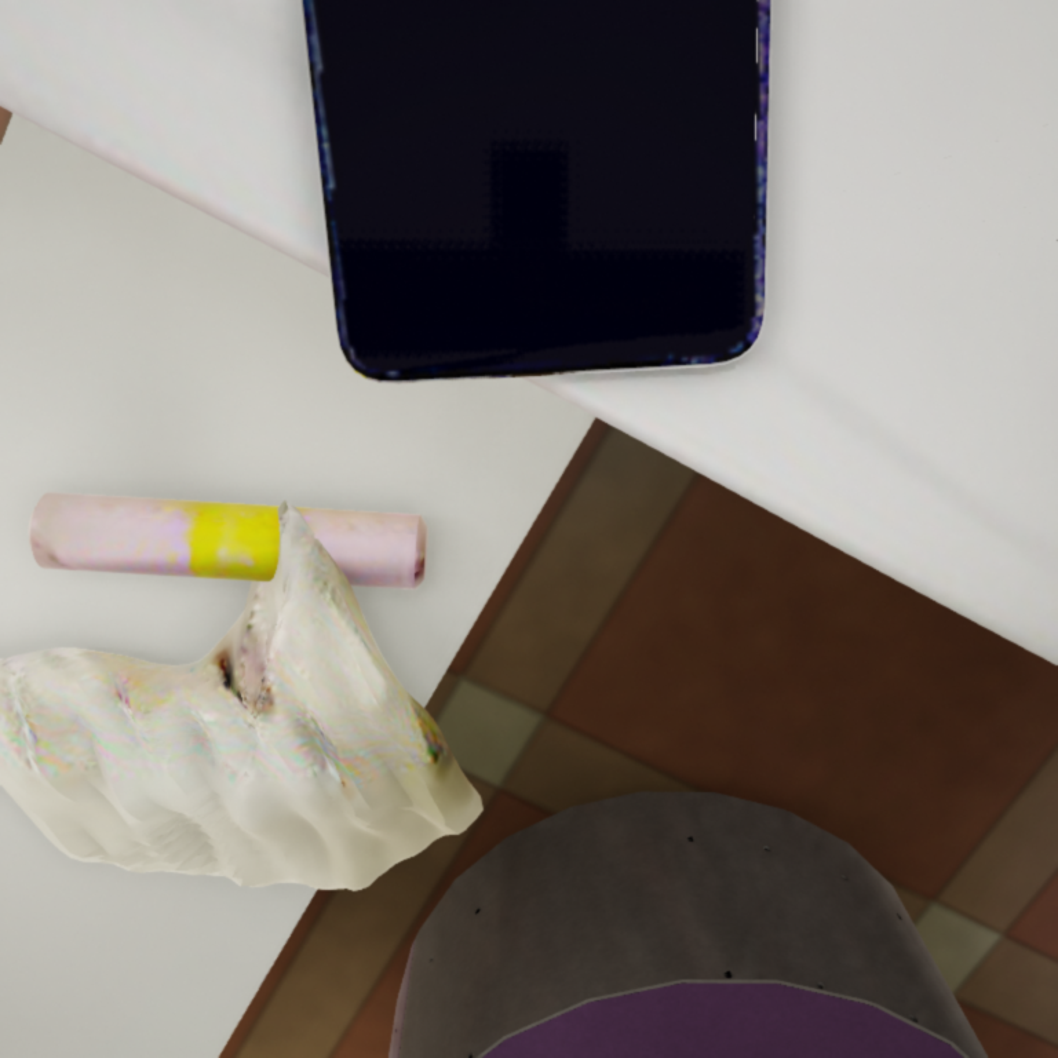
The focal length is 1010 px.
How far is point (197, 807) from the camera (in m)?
0.416
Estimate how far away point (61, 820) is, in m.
0.439
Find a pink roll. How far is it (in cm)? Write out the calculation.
Position in the image: (119, 547)
Endpoints: (29, 529), (279, 544)
Size in the image = √((279 - 29)² + (544 - 529)²) = 250 px
Real size ≈ 9.7 cm
Distance from the camera = focal length · real size / size in the image = 1010 · 9.7 / 250 = 39.2 cm
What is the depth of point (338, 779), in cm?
40.3
